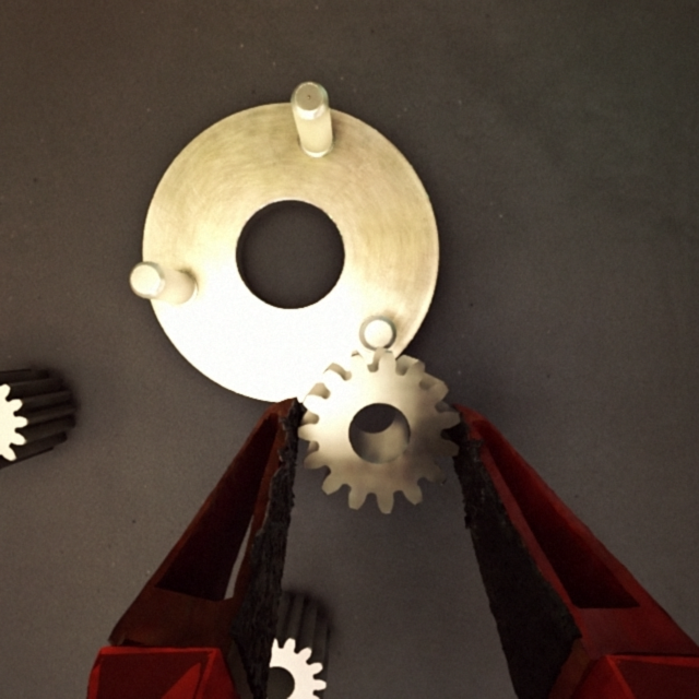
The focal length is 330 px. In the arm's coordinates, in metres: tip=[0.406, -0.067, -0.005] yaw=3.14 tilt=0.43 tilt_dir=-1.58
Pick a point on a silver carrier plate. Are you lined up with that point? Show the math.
Silver carrier plate: pixel (321, 149)
Going straight down, the gripper lands at: (366, 389)
Error right in the picture ≈ -0.022 m
Error up in the picture ≈ 0.109 m
Picture right, in the arm's axes = (cos(yaw), sin(yaw)) = (cos(3.14), sin(3.14)) = (-1.000, 0.002)
Picture up, in the arm's axes = (-sin(yaw), cos(yaw)) = (-0.002, -1.000)
Move = error right * picture right + error up * picture up = -0.022 * (-1.000, 0.002) + 0.109 * (-0.002, -1.000) = (0.022, -0.109) m
Target = tip + move = (0.406, -0.067) + (0.022, -0.109) = (0.428, -0.176) m
Length of the move = sqrt(0.022^2 + (-0.109)^2) = 0.111 m
Lined up (within 0.02 m)? 0.111 >= 0.02, so no
